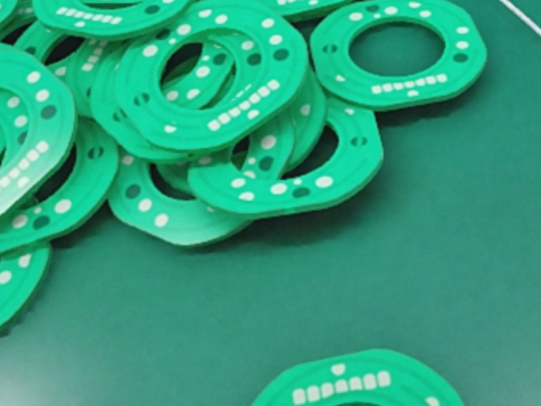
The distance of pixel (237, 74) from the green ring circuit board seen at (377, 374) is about 7 centimetres.
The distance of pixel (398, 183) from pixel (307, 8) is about 6 centimetres.
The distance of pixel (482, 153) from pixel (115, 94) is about 8 centimetres.
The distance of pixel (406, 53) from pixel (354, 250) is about 6 centimetres.
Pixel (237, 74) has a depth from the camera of 15 centimetres.
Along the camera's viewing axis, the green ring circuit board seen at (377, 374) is 12 centimetres out.
